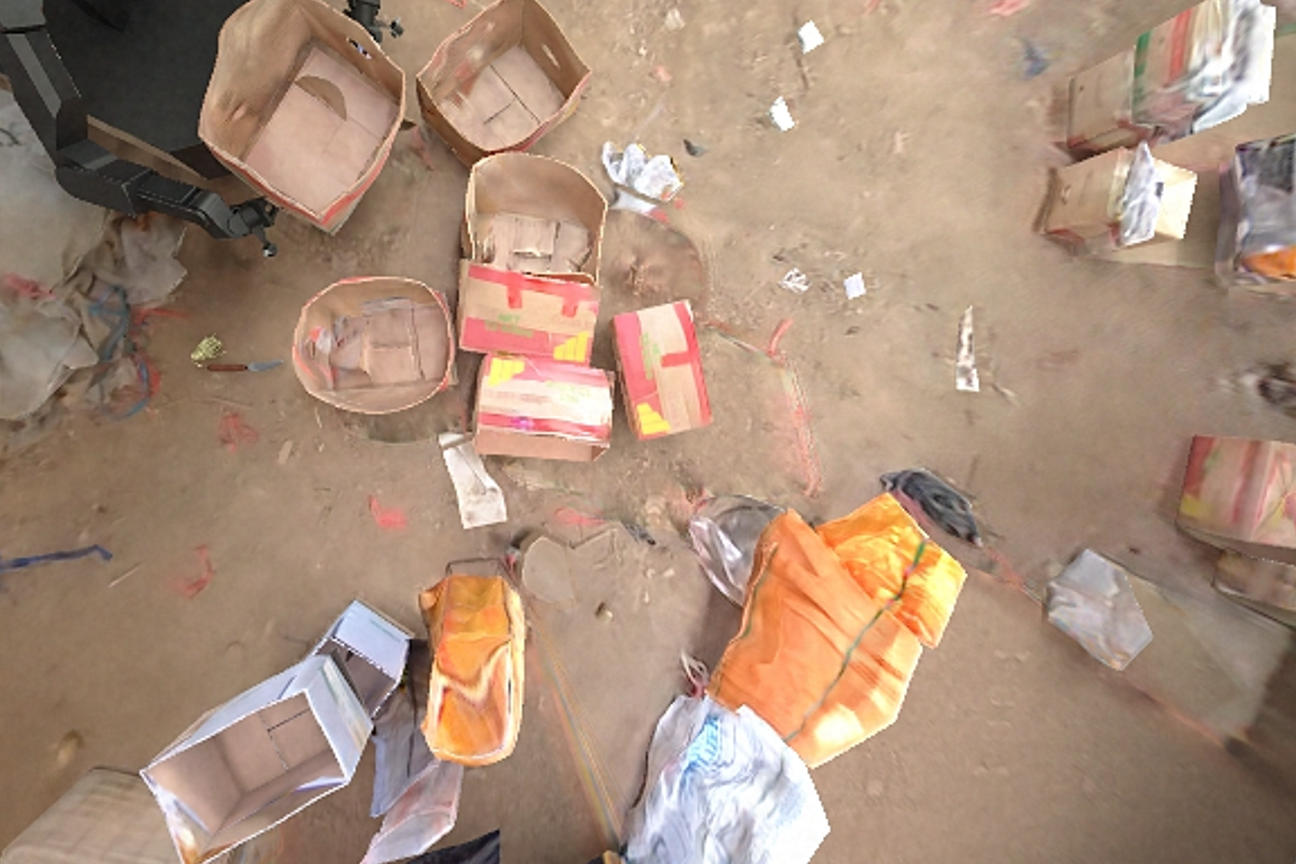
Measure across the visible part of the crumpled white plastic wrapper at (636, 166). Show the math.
Actual size: about 31.9 cm
Edges: (601, 152), (683, 186)
Size in pixels = sqrt((683 - 601)^2 + (186 - 152)^2) = 89 px
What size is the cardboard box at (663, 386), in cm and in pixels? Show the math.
Actual size: about 40.7 cm
Edges: (648, 308), (673, 434)
Size in pixels = sqrt((673 - 648)^2 + (434 - 308)^2) = 128 px
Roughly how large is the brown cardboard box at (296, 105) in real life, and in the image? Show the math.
Actual size: about 47.7 cm
Edges: (249, 184), (349, 18)
Size in pixels = sqrt((349 - 249)^2 + (184 - 18)^2) = 194 px
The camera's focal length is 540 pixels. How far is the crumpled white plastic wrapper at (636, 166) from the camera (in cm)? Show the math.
Depth = focal length * actual size / size in pixels = 540 * 31.9 / 89 = 193.6 cm
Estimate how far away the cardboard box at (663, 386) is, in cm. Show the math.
Depth = focal length * actual size / size in pixels = 540 * 40.7 / 128 = 171.7 cm
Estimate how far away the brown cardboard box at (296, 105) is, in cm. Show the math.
Depth = focal length * actual size / size in pixels = 540 * 47.7 / 194 = 132.8 cm
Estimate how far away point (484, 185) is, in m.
1.658
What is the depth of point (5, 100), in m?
1.403
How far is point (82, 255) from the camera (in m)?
1.510
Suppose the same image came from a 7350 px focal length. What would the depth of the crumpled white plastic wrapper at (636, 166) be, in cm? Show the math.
Depth = focal length * actual size / size in pixels = 7350 * 31.9 / 89 = 2634.4 cm
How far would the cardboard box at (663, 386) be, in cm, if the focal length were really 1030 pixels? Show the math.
Depth = focal length * actual size / size in pixels = 1030 * 40.7 / 128 = 327.5 cm
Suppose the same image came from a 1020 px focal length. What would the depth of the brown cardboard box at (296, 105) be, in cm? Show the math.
Depth = focal length * actual size / size in pixels = 1020 * 47.7 / 194 = 250.8 cm
